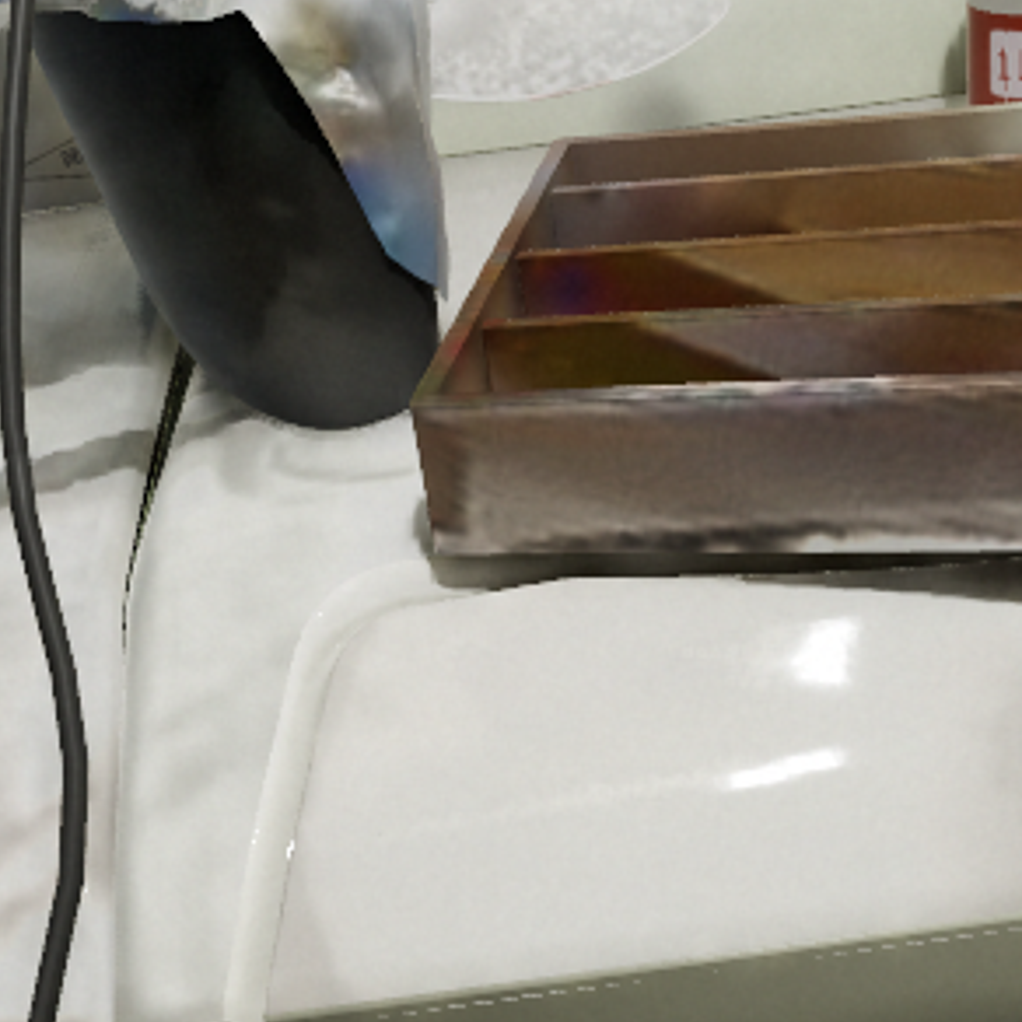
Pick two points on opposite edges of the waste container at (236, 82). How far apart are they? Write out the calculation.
Actual span ≈ 16.2 cm
Opposite edges: (53, 89), (430, 62)
Span in the image = √((430 - 53)² + (89 - 62)²) = 378 px
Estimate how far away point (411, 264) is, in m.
0.72
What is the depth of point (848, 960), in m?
0.58
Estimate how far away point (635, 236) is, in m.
0.79
